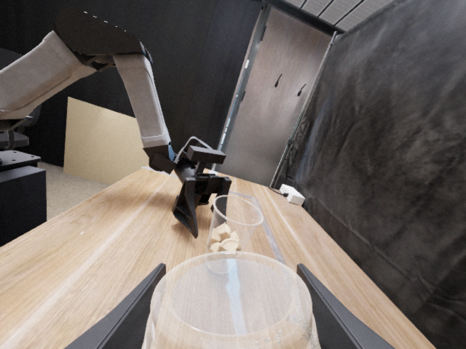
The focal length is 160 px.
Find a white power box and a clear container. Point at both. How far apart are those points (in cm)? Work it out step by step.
White power box: at (297, 198), depth ≈ 76.7 cm
Clear container: at (245, 217), depth ≈ 32.3 cm
Gap in the image plane ≈ 29.1 cm
Depth gap = 76.7 - 32.3 = 44.4 cm
Straight-line distance = sqrt(gap in the image plane^2 + depth gap^2) = sqrt(29.1^2 + 44.4^2) = 53.1 cm
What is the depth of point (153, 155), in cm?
37.9
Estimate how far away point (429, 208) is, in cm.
35.7
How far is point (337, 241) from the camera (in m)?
0.545
